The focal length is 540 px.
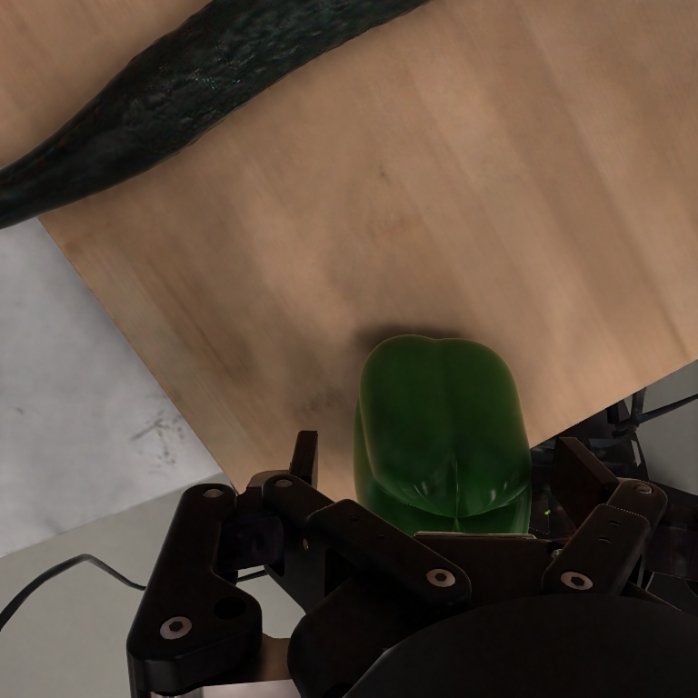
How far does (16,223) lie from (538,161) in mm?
217

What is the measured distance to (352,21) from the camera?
0.631 feet

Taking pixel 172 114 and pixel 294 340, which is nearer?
pixel 172 114

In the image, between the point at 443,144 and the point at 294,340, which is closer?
the point at 443,144

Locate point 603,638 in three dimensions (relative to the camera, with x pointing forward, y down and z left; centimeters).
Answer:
(6.6, 3.5, -3.1)

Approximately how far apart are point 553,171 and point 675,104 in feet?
0.18

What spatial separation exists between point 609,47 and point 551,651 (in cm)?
23.1

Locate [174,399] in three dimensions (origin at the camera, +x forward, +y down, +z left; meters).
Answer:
(0.257, 0.024, 0.082)

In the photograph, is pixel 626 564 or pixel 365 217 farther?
pixel 365 217

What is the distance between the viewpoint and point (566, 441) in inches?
7.37

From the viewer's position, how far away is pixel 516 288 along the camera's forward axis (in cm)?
24.0

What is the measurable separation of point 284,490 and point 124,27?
0.20 m

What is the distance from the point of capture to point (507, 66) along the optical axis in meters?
0.22

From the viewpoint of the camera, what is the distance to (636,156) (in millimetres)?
226

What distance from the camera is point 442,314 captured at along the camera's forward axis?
24.4cm

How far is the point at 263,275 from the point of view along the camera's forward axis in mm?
241

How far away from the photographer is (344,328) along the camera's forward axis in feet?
0.81

